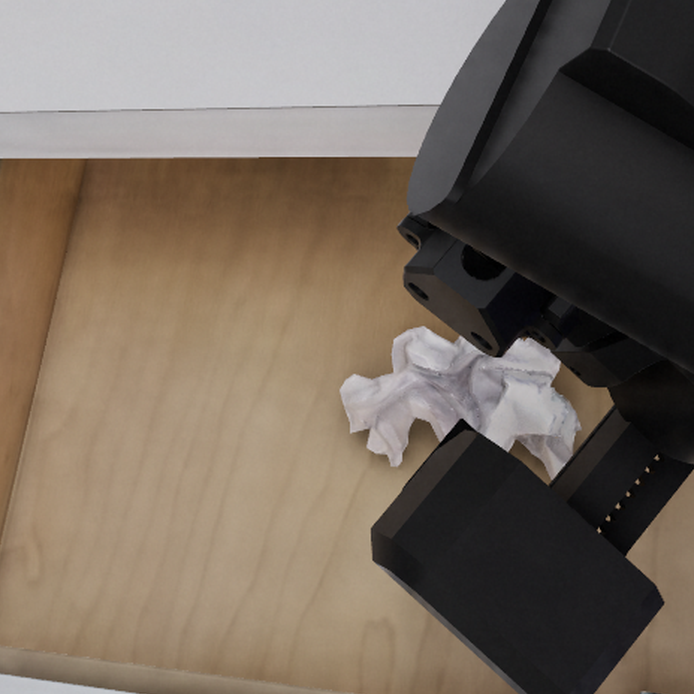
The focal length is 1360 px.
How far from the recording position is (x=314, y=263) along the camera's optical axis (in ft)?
2.145

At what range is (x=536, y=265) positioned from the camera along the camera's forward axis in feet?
0.769

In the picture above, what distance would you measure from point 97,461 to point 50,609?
0.230ft

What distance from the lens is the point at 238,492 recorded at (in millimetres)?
618

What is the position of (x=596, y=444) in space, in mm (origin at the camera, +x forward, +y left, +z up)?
(349, -61, -24)

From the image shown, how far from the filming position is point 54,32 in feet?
1.774

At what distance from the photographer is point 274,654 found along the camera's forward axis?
588 mm

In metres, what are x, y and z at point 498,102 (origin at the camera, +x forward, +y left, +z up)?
(0.230, -0.025, 0.041)

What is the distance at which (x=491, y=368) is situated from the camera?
571mm

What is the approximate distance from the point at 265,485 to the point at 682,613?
17.9 cm

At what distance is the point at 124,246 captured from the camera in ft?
2.225

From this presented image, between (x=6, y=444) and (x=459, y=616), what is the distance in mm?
354

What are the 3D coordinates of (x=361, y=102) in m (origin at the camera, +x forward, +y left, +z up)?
(0.497, -0.005, 0.089)

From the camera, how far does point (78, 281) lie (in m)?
0.676

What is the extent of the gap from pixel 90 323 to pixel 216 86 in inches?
7.55

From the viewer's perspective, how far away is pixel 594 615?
0.334 metres
